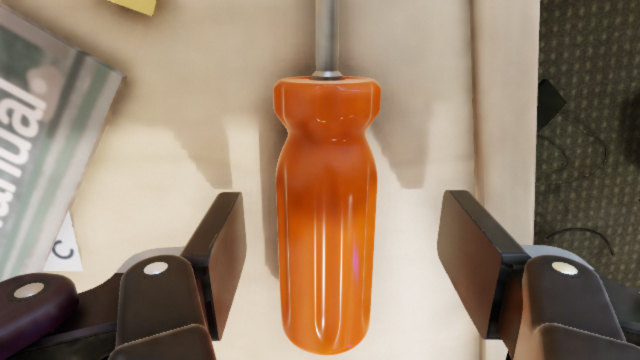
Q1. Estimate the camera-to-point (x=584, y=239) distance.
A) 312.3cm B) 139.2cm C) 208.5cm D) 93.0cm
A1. D

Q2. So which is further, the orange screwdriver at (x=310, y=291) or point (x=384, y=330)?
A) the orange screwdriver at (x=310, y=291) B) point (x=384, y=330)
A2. B

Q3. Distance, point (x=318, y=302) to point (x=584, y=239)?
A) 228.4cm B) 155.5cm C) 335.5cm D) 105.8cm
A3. D

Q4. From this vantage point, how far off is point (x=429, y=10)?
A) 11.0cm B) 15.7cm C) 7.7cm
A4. A

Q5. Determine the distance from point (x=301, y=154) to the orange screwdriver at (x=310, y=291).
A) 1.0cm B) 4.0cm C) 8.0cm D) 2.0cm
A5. B

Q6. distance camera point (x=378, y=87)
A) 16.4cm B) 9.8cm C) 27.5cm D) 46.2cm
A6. B

